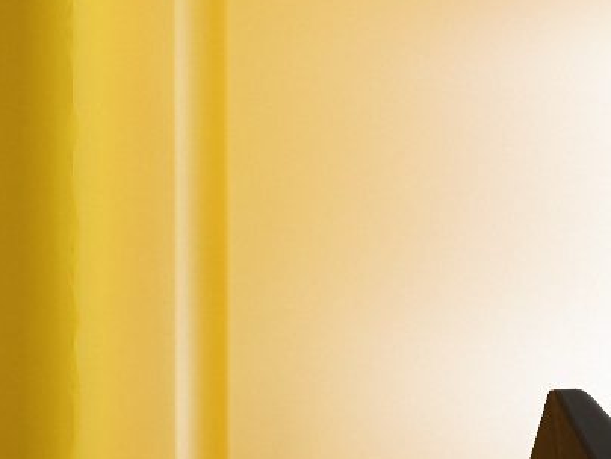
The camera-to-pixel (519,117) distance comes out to 8 inches.
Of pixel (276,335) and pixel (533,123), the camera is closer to pixel (276,335).
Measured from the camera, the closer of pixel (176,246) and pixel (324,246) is pixel (176,246).
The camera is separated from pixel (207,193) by 4 inches.
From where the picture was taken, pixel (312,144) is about 5 inches away.
